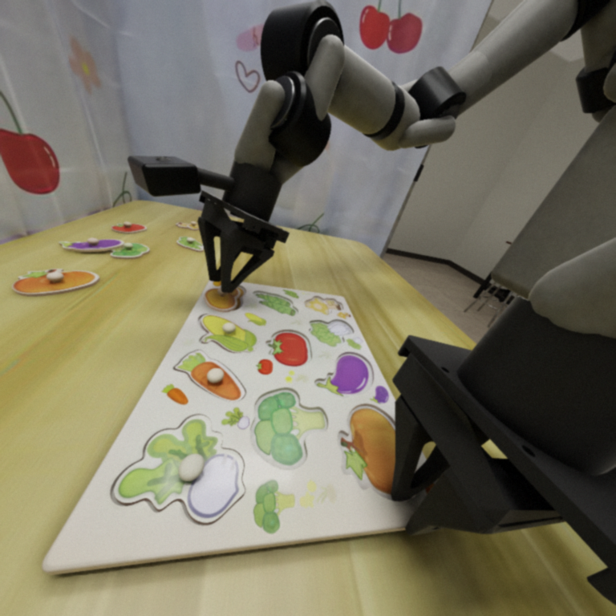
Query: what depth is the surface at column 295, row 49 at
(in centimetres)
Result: 18
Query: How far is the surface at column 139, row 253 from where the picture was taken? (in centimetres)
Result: 36
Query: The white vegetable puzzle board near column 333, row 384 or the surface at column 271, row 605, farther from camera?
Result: white vegetable puzzle board near column 333, row 384
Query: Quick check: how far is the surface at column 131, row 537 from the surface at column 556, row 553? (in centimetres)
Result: 27
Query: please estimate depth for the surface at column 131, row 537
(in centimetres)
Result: 11
